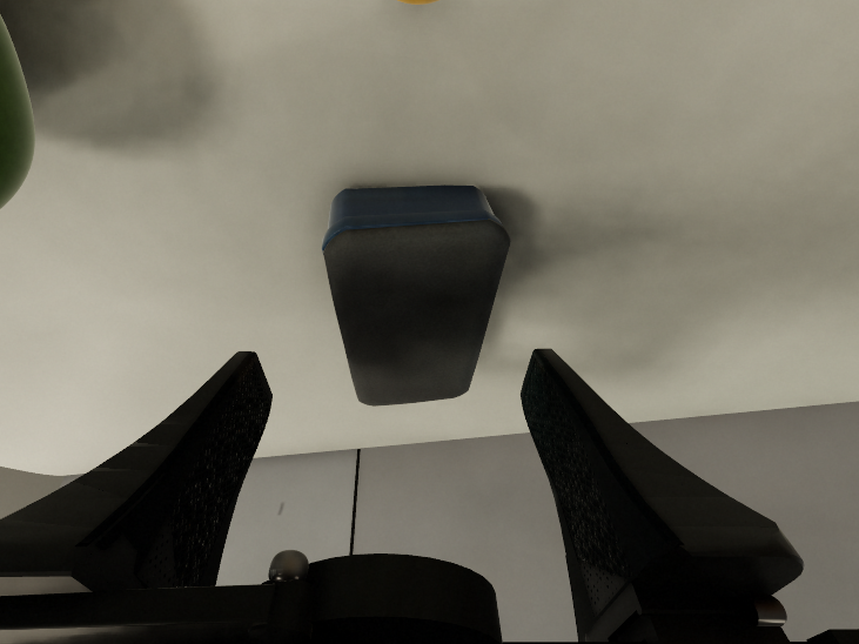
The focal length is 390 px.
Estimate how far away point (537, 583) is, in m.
0.27
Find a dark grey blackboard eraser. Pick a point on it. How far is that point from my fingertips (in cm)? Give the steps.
Where the fingertips would meet: pixel (397, 376), depth: about 13.2 cm
Dark grey blackboard eraser: pixel (402, 253), depth: about 11.1 cm
Forward = object depth - fingertip depth = 11.1 - 13.2 = -2.1 cm
Right of the fingertips: about 0.2 cm
Down from the fingertips: about -3.7 cm
Total distance = sqrt(forward^2 + right^2 + down^2) = sqrt((-2.1)^2 + 0.2^2 + (-3.7)^2) = 4.3 cm
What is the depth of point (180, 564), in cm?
8.7
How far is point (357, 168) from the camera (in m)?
0.12
